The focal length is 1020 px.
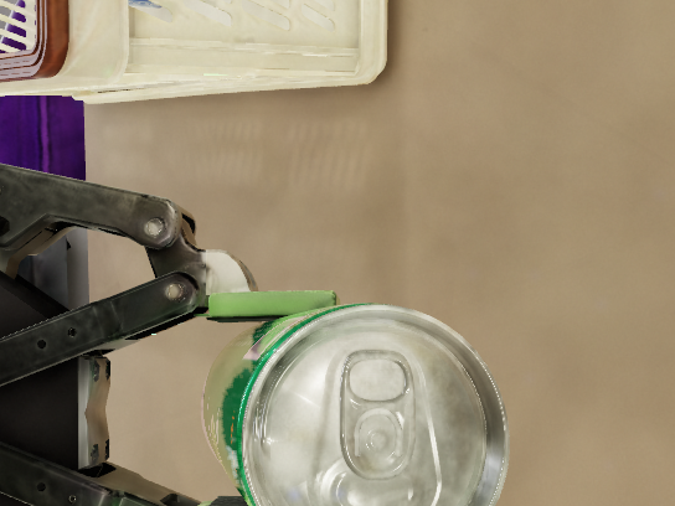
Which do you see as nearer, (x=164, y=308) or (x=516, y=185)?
(x=164, y=308)

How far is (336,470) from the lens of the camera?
18.9 centimetres

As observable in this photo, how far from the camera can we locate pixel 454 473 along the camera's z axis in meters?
0.194

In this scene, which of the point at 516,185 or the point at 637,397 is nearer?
the point at 637,397

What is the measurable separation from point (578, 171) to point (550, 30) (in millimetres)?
69

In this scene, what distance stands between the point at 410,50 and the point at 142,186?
12.68 inches

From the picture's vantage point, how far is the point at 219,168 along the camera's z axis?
2.375 feet

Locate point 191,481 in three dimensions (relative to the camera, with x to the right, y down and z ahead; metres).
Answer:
(-0.114, 0.178, 0.788)

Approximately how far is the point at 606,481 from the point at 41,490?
0.302 metres

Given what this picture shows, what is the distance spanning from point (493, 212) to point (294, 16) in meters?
0.148

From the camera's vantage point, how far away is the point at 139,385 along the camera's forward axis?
2.765 feet

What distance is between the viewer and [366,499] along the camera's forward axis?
18.9 cm

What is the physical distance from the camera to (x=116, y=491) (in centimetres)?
27.0

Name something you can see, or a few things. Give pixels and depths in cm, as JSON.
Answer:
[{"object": "cream shopping basket", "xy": [290, 27], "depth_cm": 54.3}, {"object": "can", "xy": [411, 481], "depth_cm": 19.1}]

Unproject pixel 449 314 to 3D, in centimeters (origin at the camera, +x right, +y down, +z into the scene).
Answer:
(6.1, 3.3, 55.7)

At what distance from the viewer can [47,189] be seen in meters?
0.280

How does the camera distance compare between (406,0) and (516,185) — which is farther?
(406,0)

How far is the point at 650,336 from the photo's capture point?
46.1cm
